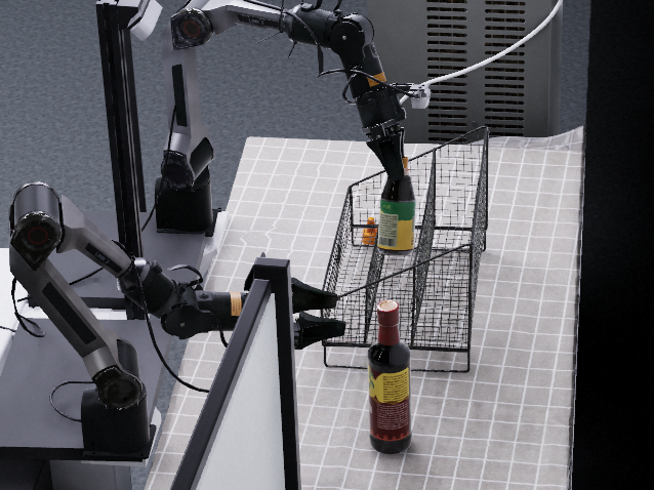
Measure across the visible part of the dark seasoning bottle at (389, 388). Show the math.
Real span ≈ 6.2 cm
Edge pixels: (368, 389), (410, 388)
Apparent span = sqrt((410 - 368)^2 + (389 - 388)^2) = 42 px
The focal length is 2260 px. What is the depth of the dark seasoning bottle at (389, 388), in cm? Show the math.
Distance from the camera = focal length * real span / apparent span = 2260 * 6.2 / 42 = 333.6 cm
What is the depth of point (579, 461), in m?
4.500
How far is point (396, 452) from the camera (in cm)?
330.5
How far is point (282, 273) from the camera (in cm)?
263.9
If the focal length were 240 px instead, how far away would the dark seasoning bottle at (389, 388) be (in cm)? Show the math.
Distance from the camera = focal length * real span / apparent span = 240 * 6.2 / 42 = 35.4 cm
